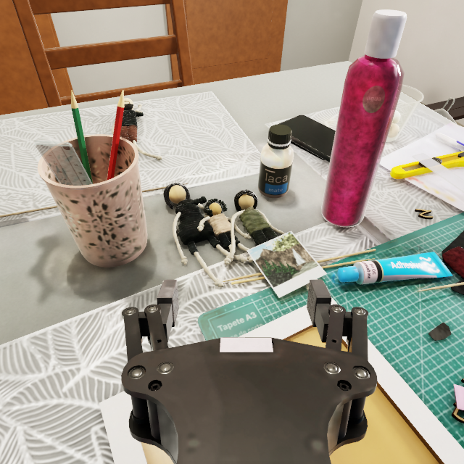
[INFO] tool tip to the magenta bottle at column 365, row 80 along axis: 20.2 cm
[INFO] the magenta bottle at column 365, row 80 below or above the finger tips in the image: Above
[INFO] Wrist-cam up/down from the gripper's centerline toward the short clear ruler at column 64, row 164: Up
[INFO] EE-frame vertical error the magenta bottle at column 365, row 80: 10.4 cm up
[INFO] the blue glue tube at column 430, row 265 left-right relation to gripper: Right
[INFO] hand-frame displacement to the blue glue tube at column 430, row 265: 21.7 cm right, then 8.8 cm down, then 18.9 cm forward
